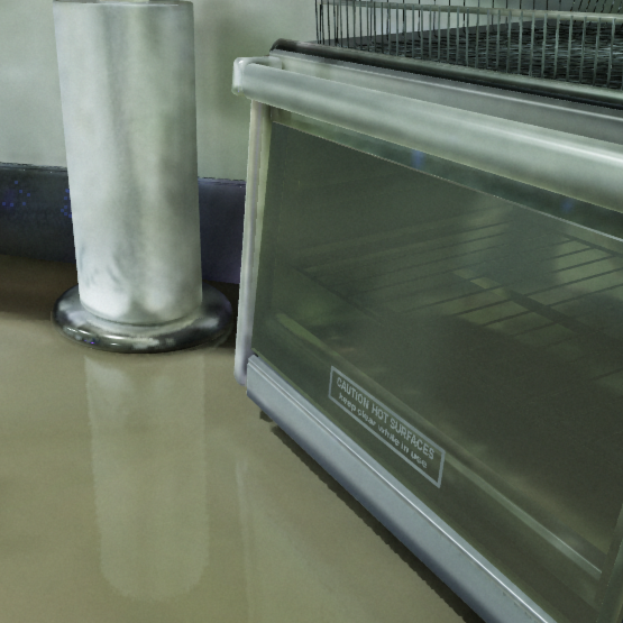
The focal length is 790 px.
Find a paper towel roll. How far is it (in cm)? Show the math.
Position in the image: (141, 58)
Edges: (123, 0), (132, 323)
Span in pixels = √((132 - 123)² + (323 - 0)²) = 323 px
True span ≈ 28.4 cm
Depth = focal length · true span / span in pixels = 790 · 28.4 / 323 = 69.5 cm
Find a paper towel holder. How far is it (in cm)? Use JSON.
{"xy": [177, 331], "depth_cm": 72.8}
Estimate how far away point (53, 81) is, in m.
0.896
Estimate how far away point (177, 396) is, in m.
0.651
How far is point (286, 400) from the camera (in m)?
0.538
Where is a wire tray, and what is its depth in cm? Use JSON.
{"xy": [578, 15], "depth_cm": 31.9}
